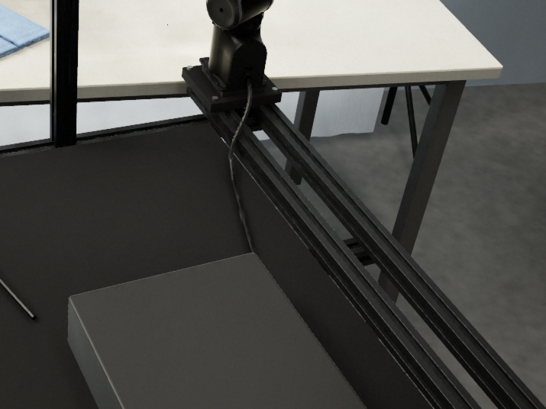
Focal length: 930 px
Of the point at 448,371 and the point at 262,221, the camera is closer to the point at 448,371.
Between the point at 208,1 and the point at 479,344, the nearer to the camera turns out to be the point at 479,344.
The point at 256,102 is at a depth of 1.45 m.
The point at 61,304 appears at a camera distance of 1.09 m.
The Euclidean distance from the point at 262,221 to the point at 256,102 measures 0.26 m.
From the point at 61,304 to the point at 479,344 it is 0.50 m.
